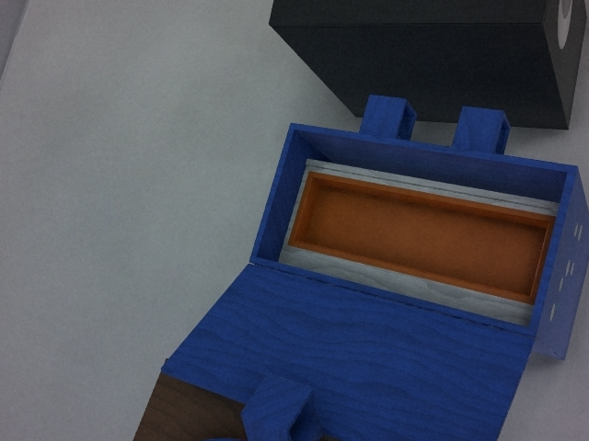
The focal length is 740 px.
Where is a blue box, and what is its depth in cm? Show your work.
Location: (366, 320)
Edge pixels: (262, 215), (529, 356)
Size in pixels = sqrt((529 - 262)^2 + (356 - 215)^2) = 302 px
Actual size ≈ 10.4 cm
Depth = focal length * actual size / size in pixels = 740 * 10.4 / 302 = 25.5 cm
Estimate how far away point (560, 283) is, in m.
0.243
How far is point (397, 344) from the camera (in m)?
0.225
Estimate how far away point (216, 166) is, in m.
0.403
